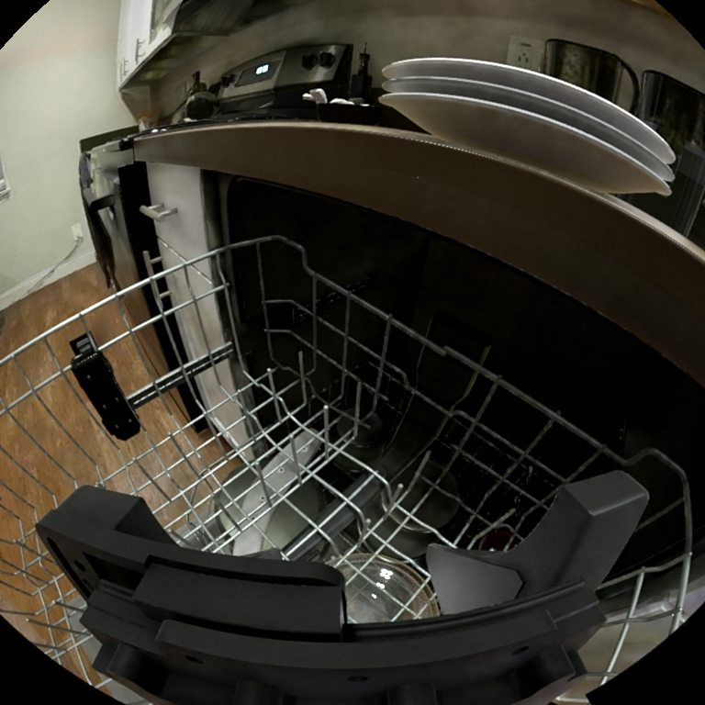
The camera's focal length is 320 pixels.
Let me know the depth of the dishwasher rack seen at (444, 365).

The range from the camera to the dishwasher rack seen at (444, 365) is 29.4cm.

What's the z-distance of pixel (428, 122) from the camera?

Judging by eye, pixel (428, 122) is 14.3cm from the camera.

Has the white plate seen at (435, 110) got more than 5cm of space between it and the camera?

yes

